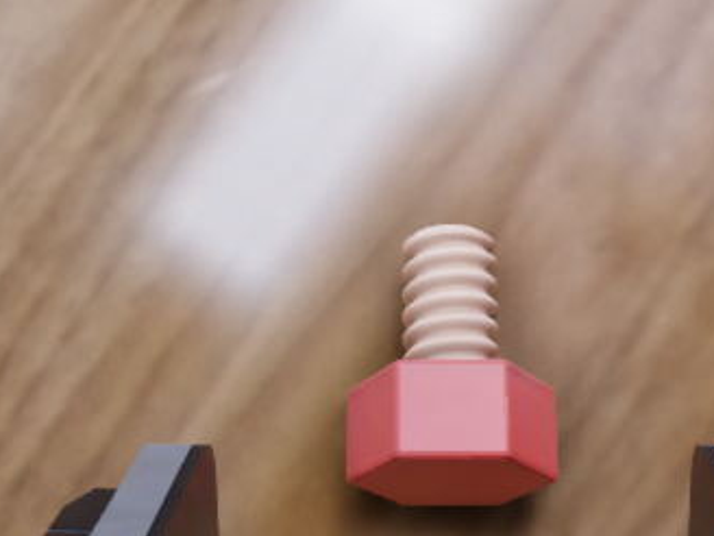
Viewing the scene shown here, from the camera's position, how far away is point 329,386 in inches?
7.75

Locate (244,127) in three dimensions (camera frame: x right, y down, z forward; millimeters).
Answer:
(-15, -19, 203)

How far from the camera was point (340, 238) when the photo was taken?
0.656 feet

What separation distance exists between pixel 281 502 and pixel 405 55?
0.207 ft

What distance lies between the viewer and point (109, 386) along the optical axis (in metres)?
0.199

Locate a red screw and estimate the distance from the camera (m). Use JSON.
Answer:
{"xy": [434, 436], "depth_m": 0.170}

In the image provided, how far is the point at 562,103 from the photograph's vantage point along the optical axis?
20.1 centimetres

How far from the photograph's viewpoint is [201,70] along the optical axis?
20.5cm

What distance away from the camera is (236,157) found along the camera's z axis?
0.203 metres

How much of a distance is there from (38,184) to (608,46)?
8.0 centimetres

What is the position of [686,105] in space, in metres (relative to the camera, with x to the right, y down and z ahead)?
(0.045, -0.022, 0.200)

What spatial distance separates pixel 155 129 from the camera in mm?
204

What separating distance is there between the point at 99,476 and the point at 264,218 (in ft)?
0.135

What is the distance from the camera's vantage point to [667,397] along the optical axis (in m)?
0.194
